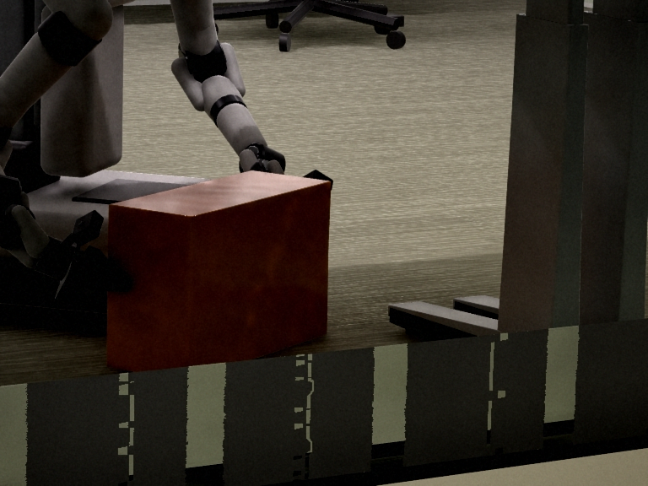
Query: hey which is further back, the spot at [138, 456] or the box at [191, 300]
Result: box at [191, 300]
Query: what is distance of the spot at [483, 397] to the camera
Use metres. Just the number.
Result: 3.59
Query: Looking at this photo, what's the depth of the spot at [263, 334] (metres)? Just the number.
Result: 4.12
